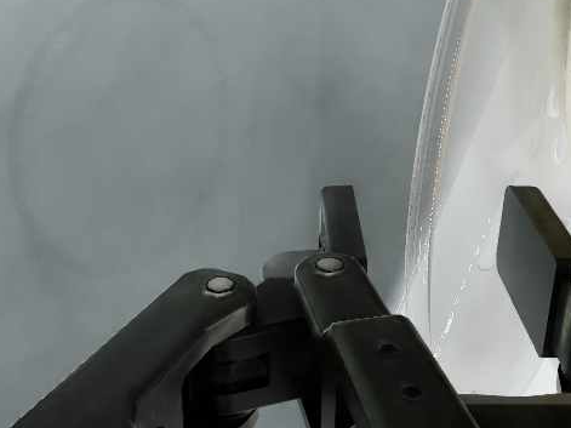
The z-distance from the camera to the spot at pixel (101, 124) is 26.5 cm.
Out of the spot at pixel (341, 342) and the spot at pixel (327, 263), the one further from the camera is the spot at pixel (327, 263).
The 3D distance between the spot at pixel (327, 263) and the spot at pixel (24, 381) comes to 14.6 cm.
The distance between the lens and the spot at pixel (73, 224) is 25.1 cm.
